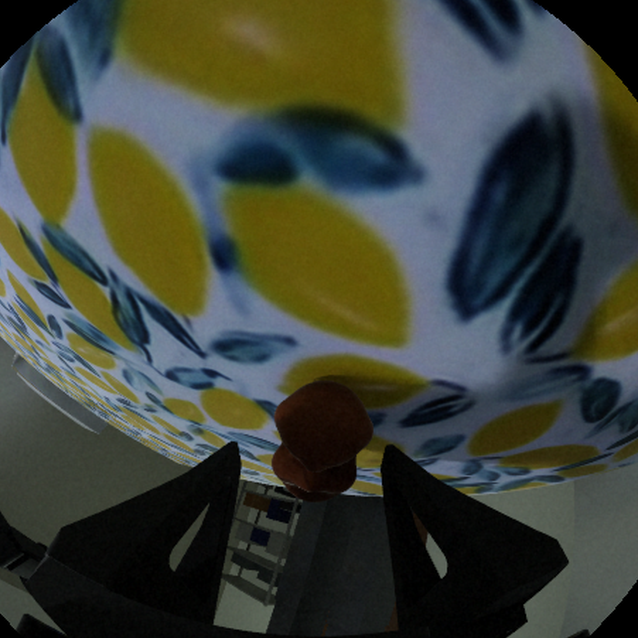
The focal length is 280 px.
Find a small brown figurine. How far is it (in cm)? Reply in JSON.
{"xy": [341, 422], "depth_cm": 8.0}
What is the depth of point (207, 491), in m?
0.070
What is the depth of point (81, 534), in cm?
3.4
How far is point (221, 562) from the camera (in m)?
0.074
